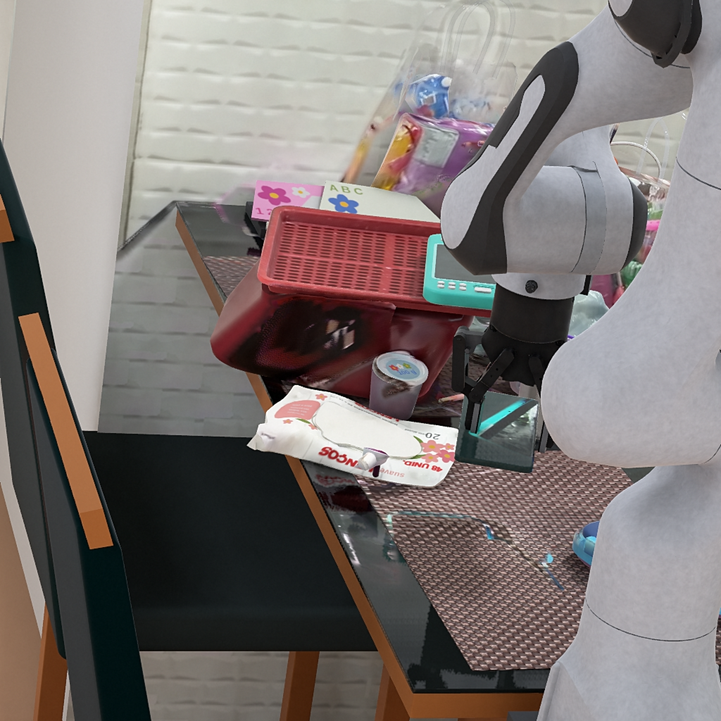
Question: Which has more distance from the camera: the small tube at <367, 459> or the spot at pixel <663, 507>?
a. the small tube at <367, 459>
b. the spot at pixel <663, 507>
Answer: a. the small tube at <367, 459>

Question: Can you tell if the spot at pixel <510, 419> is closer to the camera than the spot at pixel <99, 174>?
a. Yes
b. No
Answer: a. Yes

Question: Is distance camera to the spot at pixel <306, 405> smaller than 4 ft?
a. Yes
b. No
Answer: b. No

